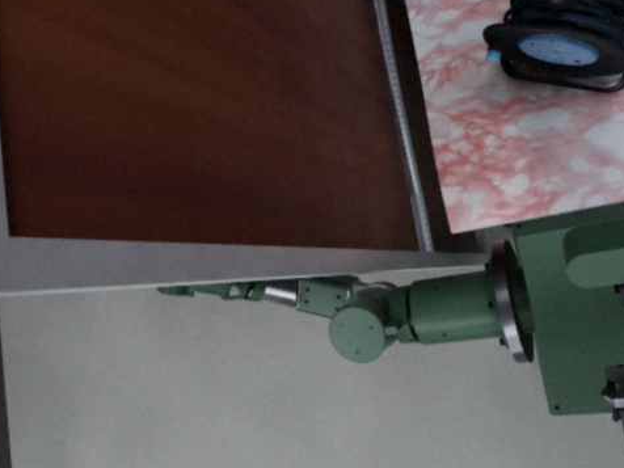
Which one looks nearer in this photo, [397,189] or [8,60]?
[8,60]

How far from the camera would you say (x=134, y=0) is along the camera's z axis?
22.23 inches

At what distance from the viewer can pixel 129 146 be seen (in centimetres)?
51.8

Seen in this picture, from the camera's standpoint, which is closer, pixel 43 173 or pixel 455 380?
pixel 43 173

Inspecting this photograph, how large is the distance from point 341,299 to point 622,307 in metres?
0.408

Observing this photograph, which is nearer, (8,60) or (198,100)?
(8,60)

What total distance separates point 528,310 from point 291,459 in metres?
1.580

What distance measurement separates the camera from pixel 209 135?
2.093 ft

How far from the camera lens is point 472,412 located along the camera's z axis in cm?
193.8

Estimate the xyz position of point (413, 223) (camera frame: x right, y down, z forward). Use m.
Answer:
(0.210, -0.022, 1.301)

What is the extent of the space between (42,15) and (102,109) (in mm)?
83

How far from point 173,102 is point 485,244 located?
1.504 m

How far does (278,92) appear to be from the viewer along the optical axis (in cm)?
81.6

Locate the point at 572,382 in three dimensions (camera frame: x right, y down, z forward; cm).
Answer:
(65.1, 37.1, 160.8)

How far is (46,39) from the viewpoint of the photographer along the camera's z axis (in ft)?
1.489

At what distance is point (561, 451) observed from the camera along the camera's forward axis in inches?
72.12

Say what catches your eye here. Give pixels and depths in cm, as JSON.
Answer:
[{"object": "black cable reel", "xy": [547, 38], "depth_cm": 96.9}]

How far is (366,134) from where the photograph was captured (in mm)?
1126
